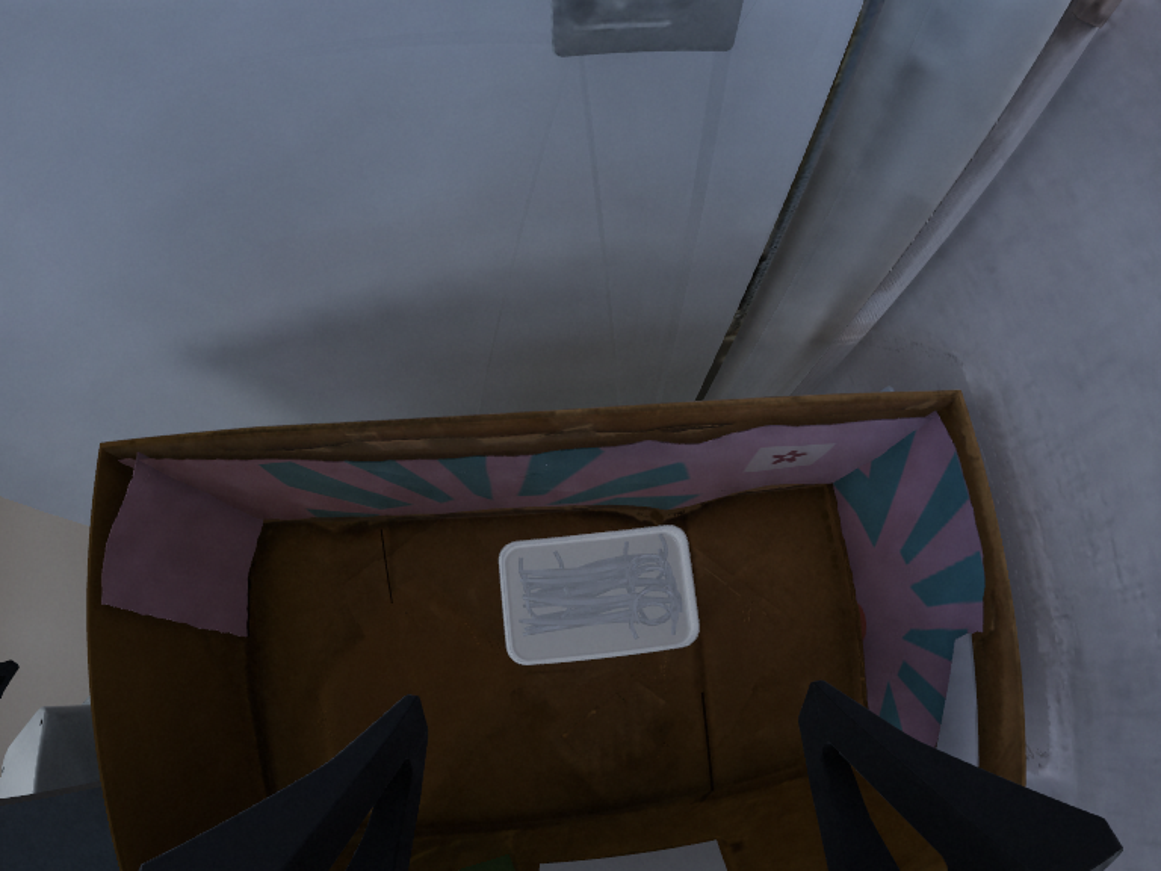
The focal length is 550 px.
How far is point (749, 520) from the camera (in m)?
0.249
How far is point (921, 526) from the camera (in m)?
0.179
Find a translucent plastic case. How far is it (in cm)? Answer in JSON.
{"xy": [634, 607], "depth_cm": 21.7}
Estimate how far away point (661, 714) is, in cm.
22.0
